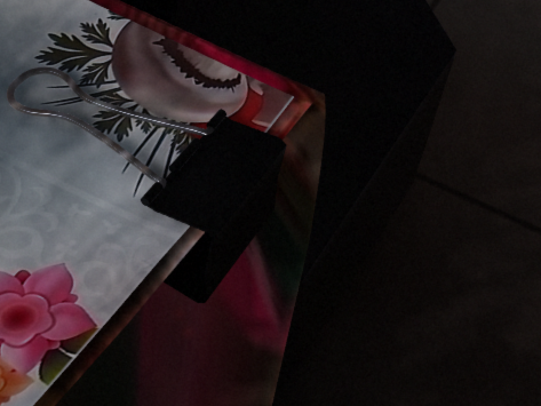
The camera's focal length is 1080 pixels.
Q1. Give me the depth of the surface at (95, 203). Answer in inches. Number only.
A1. 13.8

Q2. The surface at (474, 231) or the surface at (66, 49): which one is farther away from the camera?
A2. surface at (474, 231)

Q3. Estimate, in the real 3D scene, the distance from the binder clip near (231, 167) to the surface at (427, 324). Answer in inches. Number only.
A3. 34.9

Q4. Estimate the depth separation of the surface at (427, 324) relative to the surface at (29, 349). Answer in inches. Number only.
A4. 35.8

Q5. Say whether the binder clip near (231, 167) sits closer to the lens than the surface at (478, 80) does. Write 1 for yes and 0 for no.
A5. 1

